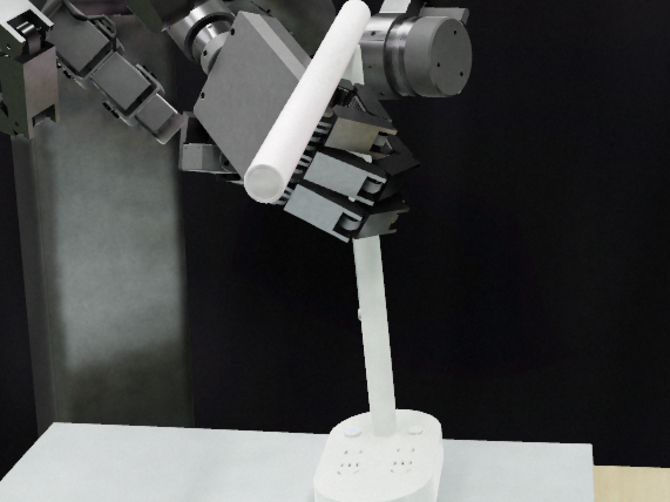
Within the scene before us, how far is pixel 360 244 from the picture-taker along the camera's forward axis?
1152mm

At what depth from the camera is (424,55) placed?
1308 mm

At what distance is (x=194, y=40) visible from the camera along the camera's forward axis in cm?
113.4

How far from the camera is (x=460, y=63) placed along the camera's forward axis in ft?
4.415

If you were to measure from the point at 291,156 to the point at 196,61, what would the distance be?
0.331 metres

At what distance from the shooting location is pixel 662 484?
1230 millimetres

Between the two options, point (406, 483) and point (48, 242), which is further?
point (48, 242)

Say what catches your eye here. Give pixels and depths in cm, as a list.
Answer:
- white desk lamp [384, 494]: 110.1 cm

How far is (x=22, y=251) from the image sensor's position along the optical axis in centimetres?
149.3

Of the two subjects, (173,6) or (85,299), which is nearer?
(173,6)

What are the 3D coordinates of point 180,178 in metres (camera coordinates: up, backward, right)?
(0.070, -1.422, -0.152)

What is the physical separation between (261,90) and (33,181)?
39.8 centimetres

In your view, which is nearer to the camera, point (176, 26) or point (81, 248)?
point (176, 26)

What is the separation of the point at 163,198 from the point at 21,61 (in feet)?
2.060

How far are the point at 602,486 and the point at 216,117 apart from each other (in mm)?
464

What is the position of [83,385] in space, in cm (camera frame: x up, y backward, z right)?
(-13.4, -142.8, -24.8)

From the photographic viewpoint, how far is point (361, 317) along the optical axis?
1175 millimetres

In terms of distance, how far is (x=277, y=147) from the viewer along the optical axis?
2.781 ft
